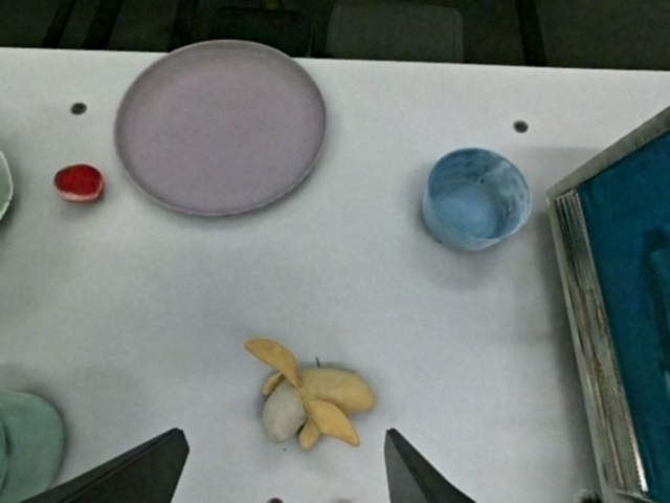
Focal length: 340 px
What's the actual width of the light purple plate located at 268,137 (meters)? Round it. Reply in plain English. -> The span of the light purple plate located at 268,137 from edge to edge is 0.27 m.
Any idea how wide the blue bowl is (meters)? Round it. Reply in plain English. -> In reality, the blue bowl is 0.12 m wide.
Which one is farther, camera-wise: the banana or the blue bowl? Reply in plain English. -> Comparing the banana with the blue bowl, the object at greater depth is the blue bowl.
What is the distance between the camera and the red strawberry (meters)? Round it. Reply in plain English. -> The picture puts the red strawberry at a depth of 0.38 m.
